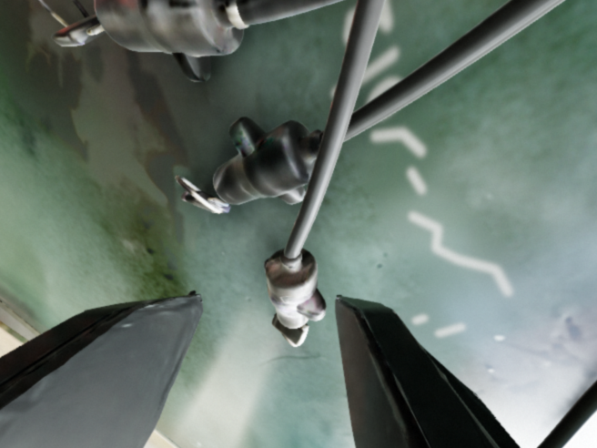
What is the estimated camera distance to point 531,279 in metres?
0.093

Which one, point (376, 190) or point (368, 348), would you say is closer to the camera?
point (368, 348)

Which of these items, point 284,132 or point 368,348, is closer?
point 368,348

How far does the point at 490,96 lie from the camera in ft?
0.238

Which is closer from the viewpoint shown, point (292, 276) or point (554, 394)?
point (292, 276)

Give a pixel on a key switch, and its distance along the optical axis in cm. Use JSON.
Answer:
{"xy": [290, 301], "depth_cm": 9.3}

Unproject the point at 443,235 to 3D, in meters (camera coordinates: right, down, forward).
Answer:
(0.068, 0.005, 0.096)

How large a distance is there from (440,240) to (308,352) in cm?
11.5

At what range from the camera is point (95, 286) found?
0.189 m

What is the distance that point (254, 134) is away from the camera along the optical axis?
0.249 feet

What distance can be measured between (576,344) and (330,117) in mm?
158

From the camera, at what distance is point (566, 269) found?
8.8cm

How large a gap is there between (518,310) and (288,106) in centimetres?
14.7

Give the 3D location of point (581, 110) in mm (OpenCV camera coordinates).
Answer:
(97, -39, 68)

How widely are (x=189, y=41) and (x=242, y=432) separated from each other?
0.313 meters

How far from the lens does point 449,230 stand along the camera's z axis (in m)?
0.094

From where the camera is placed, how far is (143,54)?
0.327ft

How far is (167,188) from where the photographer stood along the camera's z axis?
12.7 cm
